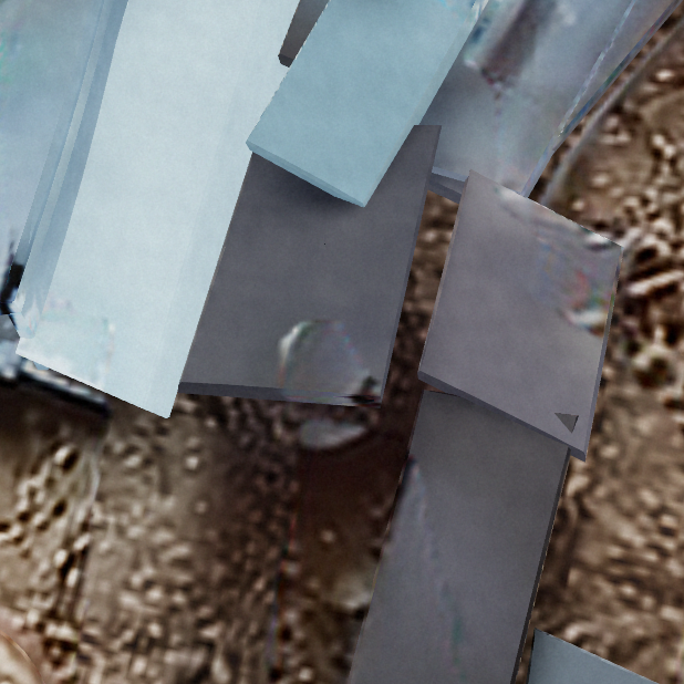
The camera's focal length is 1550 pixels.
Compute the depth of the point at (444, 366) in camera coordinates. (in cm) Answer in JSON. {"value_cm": 32.1}
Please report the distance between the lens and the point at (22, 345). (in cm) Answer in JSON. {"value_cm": 33.0}
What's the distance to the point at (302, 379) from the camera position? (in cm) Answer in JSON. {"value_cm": 31.4}
